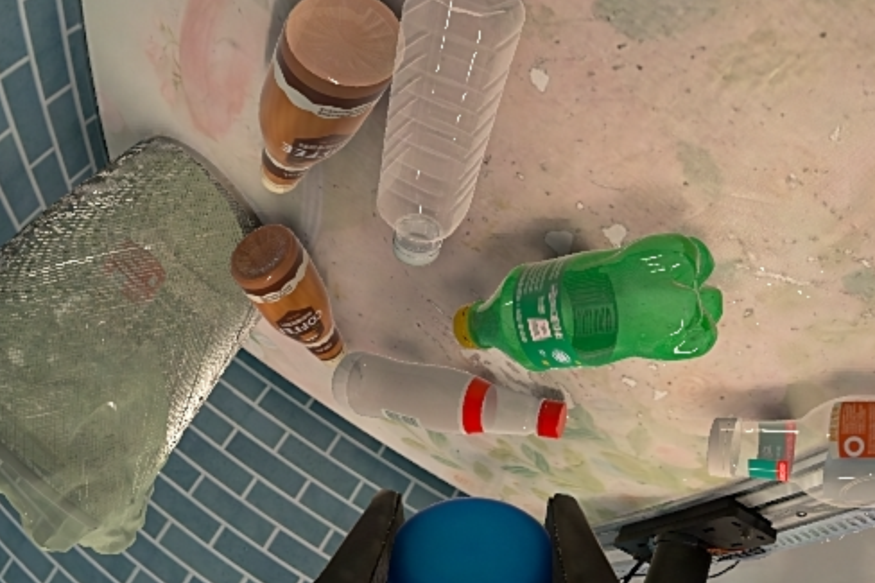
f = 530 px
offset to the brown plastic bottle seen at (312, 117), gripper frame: left: 82 mm / up: 39 mm / forward: 173 mm
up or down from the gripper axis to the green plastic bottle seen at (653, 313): down
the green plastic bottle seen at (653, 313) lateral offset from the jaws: right: 73 mm
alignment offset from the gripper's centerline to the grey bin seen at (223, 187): left: 224 mm / down: 42 mm
